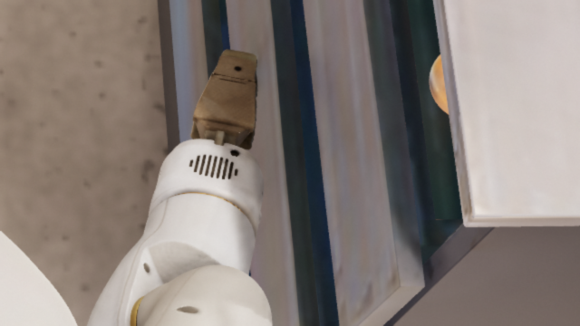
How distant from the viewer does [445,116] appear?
1.253m

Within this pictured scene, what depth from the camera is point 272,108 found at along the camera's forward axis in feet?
4.542

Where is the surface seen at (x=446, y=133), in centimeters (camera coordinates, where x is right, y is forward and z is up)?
(11.4, 124.7, 2.2)

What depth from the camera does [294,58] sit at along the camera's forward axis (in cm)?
138.1

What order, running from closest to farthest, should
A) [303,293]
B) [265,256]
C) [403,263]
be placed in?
[403,263], [303,293], [265,256]

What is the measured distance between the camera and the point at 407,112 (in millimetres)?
1134

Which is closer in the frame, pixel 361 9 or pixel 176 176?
pixel 361 9

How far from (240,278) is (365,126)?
0.429ft

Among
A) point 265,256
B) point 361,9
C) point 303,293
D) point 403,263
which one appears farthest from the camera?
point 265,256

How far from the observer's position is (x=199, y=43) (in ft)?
5.456

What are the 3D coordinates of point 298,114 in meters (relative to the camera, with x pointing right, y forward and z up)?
(0.007, 1.363, 0.039)

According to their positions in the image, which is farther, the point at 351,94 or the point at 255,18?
the point at 255,18

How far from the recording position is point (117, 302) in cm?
115.1

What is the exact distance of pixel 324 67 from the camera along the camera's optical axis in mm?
1228

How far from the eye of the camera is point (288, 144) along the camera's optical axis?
4.432 ft

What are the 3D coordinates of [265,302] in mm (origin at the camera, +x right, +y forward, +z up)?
(-16, 1142, -93)

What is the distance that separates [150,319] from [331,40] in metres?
0.252

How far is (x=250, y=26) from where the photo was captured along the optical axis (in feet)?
4.783

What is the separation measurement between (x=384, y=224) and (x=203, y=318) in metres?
0.130

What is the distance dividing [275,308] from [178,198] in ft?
0.658

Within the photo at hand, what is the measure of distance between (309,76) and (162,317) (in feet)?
1.192

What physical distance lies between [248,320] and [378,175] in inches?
4.99

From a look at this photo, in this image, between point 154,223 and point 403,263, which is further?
point 154,223
